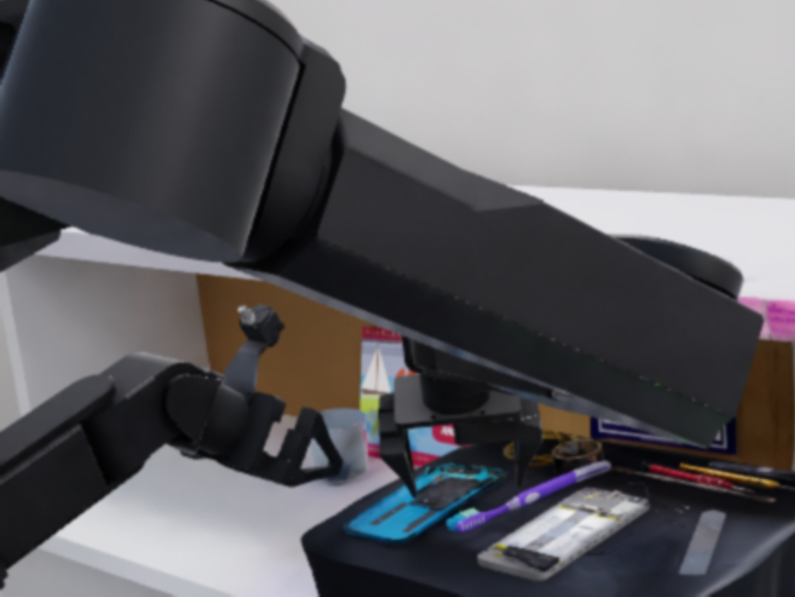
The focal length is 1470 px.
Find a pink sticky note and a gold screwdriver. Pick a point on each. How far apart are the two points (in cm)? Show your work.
Pink sticky note: at (781, 328), depth: about 115.7 cm
Gold screwdriver: at (750, 481), depth: about 127.2 cm
Difference in the image plane: about 13.8 cm
Depth difference = 127.2 - 115.7 = 11.5 cm
Distance = sqrt(difference in the image plane^2 + depth difference^2) = sqrt(13.8^2 + 11.5^2) = 18.0 cm
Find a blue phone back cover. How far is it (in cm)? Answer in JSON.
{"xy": [398, 521], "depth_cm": 127.7}
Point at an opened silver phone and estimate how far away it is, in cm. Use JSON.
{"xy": [544, 533], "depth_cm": 120.7}
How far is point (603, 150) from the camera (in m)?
1.69
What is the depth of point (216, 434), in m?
1.21
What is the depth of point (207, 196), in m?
0.60
